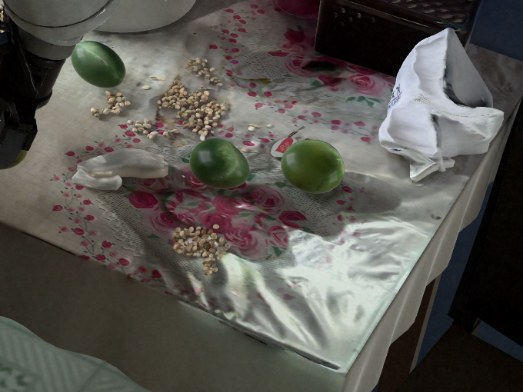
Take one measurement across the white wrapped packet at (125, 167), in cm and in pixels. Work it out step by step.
Actual size ≈ 12.1 cm
Edge pixels: (73, 182), (164, 157)
Size in the image = √((164 − 73)² + (182 − 157)²) = 94 px
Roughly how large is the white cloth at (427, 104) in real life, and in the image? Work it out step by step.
Actual size ≈ 14.7 cm
Edge pixels: (403, 63), (457, 155)
Size in the image = √((457 − 403)² + (155 − 63)²) = 107 px
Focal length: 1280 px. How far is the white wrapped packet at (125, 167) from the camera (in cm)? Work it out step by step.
Distance = focal length × actual size ÷ size in the image = 1280 × 12.1 ÷ 94 = 164.8 cm
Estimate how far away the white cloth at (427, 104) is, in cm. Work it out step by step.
Distance = focal length × actual size ÷ size in the image = 1280 × 14.7 ÷ 107 = 175.9 cm
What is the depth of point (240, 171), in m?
1.586
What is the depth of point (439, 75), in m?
1.755
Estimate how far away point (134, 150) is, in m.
1.639
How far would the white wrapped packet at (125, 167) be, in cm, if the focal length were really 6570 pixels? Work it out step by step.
Distance = focal length × actual size ÷ size in the image = 6570 × 12.1 ÷ 94 = 845.7 cm
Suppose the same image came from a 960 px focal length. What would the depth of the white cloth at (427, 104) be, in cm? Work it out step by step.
Distance = focal length × actual size ÷ size in the image = 960 × 14.7 ÷ 107 = 131.9 cm
